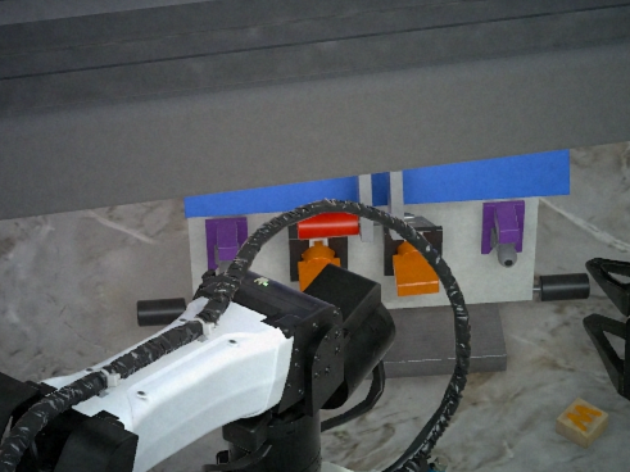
hey which is further back, the spot at pixel (104, 26) or the small wooden block at (583, 425)
Answer: the small wooden block at (583, 425)
the depth at the clip at (502, 221)? In m, please.
Answer: 1.70 metres
Quick one: the spot at pixel (570, 414) or the spot at pixel (255, 137), which is farther out from the camera?
Answer: the spot at pixel (570, 414)
Say the depth of the spot at pixel (565, 336). In m, please.
Answer: 1.87 metres
depth from camera for the spot at pixel (338, 216)
In m, please.
Answer: 1.54 metres
Depth reading at the spot at pixel (54, 420)? In m, please.
Answer: 1.22 metres
distance camera the spot at pixel (195, 254)
In m, please.
Answer: 1.73 metres
